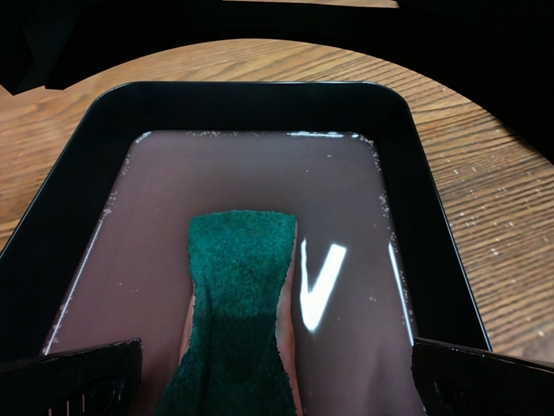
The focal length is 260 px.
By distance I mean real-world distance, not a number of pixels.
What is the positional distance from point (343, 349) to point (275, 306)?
0.124 feet

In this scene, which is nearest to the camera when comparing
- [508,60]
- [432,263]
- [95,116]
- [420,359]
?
[508,60]

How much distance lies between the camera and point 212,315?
0.107 metres

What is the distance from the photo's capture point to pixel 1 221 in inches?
6.49

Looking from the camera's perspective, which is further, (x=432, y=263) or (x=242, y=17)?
(x=432, y=263)

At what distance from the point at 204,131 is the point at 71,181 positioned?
0.086 meters

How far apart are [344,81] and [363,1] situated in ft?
0.776

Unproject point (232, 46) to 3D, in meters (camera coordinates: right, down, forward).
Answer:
(-0.046, -0.165, 0.266)

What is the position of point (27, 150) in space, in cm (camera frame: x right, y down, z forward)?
(-18.8, -4.3, 19.6)

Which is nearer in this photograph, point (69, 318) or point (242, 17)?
point (242, 17)

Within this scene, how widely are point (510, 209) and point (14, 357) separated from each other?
0.874 ft

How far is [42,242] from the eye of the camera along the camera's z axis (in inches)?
4.76

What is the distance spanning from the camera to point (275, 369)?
0.098m

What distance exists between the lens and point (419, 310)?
118mm

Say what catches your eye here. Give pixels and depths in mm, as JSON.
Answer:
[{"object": "green sponge", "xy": [258, 272], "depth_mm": 114}]

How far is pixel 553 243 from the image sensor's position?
15.0 cm

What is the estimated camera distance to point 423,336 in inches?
4.50

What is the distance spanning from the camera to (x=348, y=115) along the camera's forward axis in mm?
175
